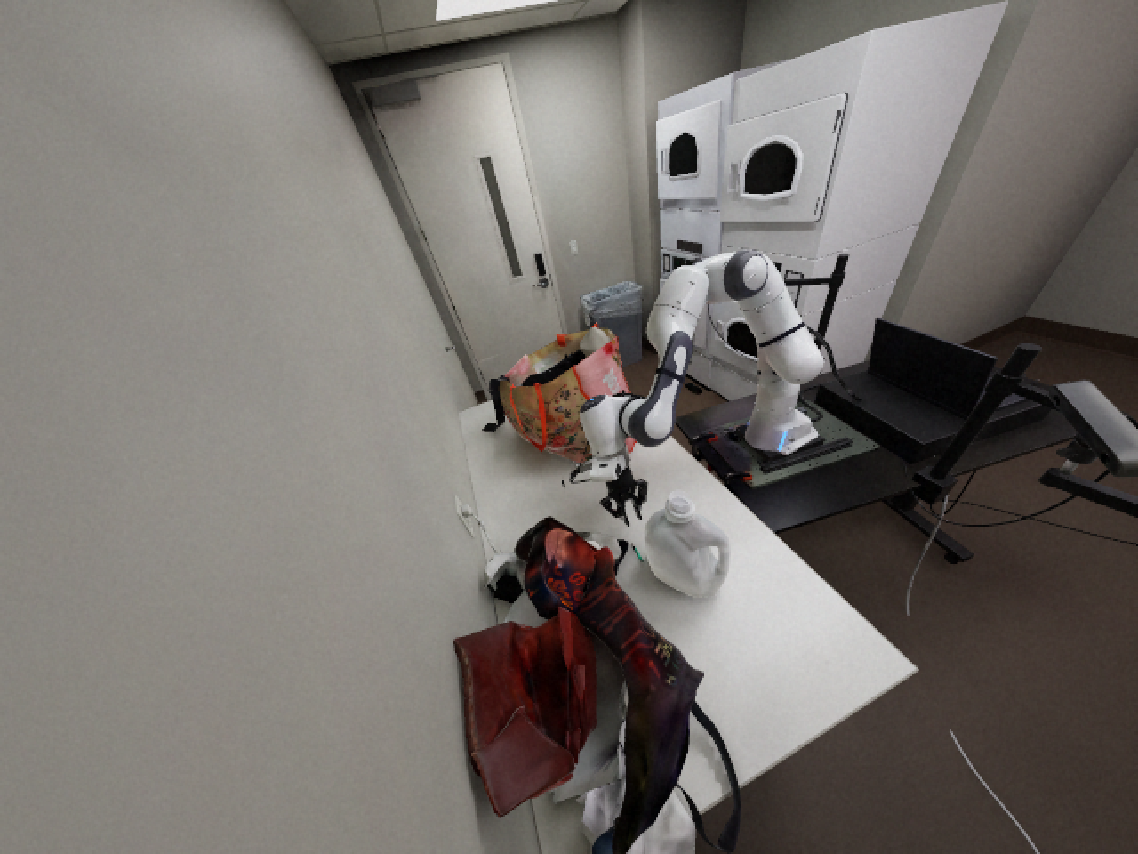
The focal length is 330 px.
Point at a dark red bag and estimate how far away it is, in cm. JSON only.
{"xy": [507, 687], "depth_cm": 52.2}
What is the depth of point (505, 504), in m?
1.155
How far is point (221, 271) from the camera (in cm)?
33.8
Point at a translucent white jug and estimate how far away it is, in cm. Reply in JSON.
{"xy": [689, 536], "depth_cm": 68.2}
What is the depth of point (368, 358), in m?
0.674
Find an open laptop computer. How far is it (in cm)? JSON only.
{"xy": [893, 351], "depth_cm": 112.7}
